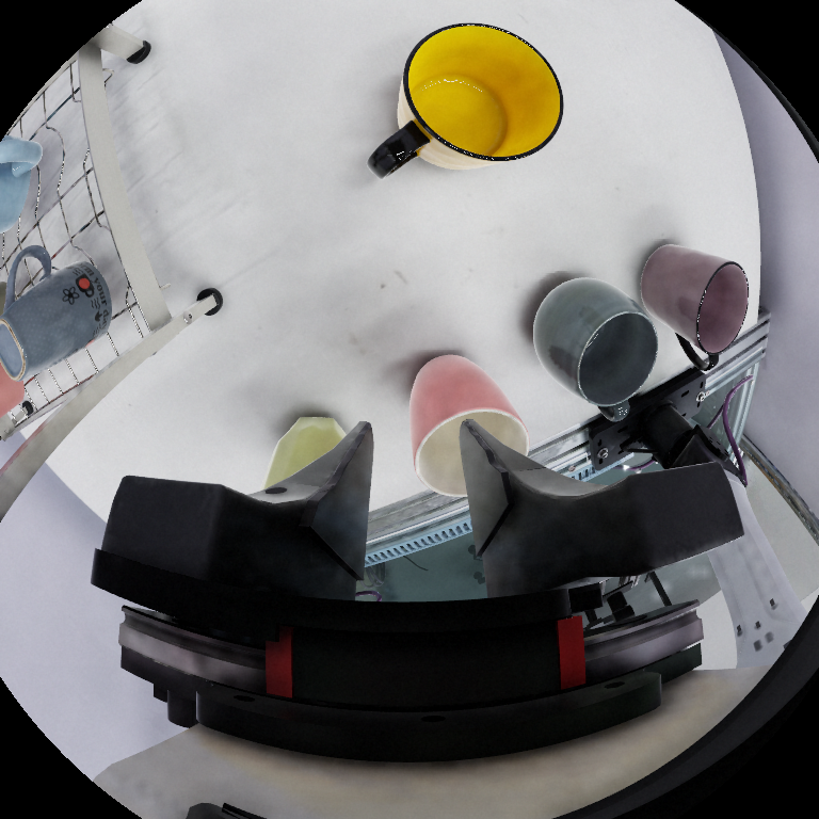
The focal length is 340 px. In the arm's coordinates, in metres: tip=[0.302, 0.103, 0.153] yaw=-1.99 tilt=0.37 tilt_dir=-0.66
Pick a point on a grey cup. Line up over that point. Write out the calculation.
Grey cup: pixel (38, 342)
Spot straight below the gripper: (394, 309)
Gap right in the image ≈ -0.231 m
Gap up in the image ≈ 0.059 m, ignoring height (the point only appears below the landing spot because of the viewpoint)
Image right, in the arm's axes = (cos(yaw), sin(yaw)) = (cos(-1.99), sin(-1.99)) = (-0.407, -0.913)
Image up, in the arm's axes = (-sin(yaw), cos(yaw)) = (0.913, -0.407)
Move = gap right · image right + gap up · image up = -0.231 · (-0.407, -0.913) + 0.059 · (0.913, -0.407) = (0.148, 0.187) m
Goal = tip + move = (0.302, 0.103) + (0.148, 0.187) = (0.450, 0.290) m
Distance to move = √(0.148² + 0.187²) = 0.238 m
Lined up to begin with (within 0.02 m)? 0.238 ≥ 0.02, so no
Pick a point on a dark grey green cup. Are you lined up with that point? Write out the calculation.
Dark grey green cup: pixel (600, 343)
Spot straight below the gripper: (394, 309)
Gap right in the image ≈ 0.196 m
Gap up in the image ≈ -0.030 m
Image right, in the arm's axes = (cos(yaw), sin(yaw)) = (cos(-1.99), sin(-1.99)) = (-0.407, -0.913)
Image up, in the arm's axes = (-sin(yaw), cos(yaw)) = (0.913, -0.407)
Move = gap right · image right + gap up · image up = 0.196 · (-0.407, -0.913) + (-0.030) · (0.913, -0.407) = (-0.107, -0.167) m
Goal = tip + move = (0.302, 0.103) + (-0.107, -0.167) = (0.195, -0.064) m
Distance to move = √((-0.107)² + (-0.167)²) = 0.198 m
Lined up (within 0.02 m)? 0.198 ≥ 0.02, so no
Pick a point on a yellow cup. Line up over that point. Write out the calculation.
Yellow cup: pixel (449, 99)
Spot straight below the gripper: (394, 309)
Gap right in the image ≈ 0.045 m
Gap up in the image ≈ 0.172 m
Image right, in the arm's axes = (cos(yaw), sin(yaw)) = (cos(-1.99), sin(-1.99)) = (-0.407, -0.913)
Image up, in the arm's axes = (-sin(yaw), cos(yaw)) = (0.913, -0.407)
Move = gap right · image right + gap up · image up = 0.045 · (-0.407, -0.913) + 0.172 · (0.913, -0.407) = (0.139, -0.111) m
Goal = tip + move = (0.302, 0.103) + (0.139, -0.111) = (0.441, -0.008) m
Distance to move = √(0.139² + (-0.111)²) = 0.178 m
Lined up to begin with (within 0.02 m)? 0.178 ≥ 0.02, so no
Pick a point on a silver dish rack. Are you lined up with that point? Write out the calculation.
Silver dish rack: pixel (139, 267)
Spot straight below the gripper: (394, 309)
Gap right in the image ≈ -0.177 m
Gap up in the image ≈ 0.077 m
Image right, in the arm's axes = (cos(yaw), sin(yaw)) = (cos(-1.99), sin(-1.99)) = (-0.407, -0.913)
Image up, in the arm's axes = (-sin(yaw), cos(yaw)) = (0.913, -0.407)
Move = gap right · image right + gap up · image up = -0.177 · (-0.407, -0.913) + 0.077 · (0.913, -0.407) = (0.142, 0.130) m
Goal = tip + move = (0.302, 0.103) + (0.142, 0.130) = (0.444, 0.233) m
Distance to move = √(0.142² + 0.130²) = 0.193 m
Lined up (within 0.02 m)? 0.193 ≥ 0.02, so no
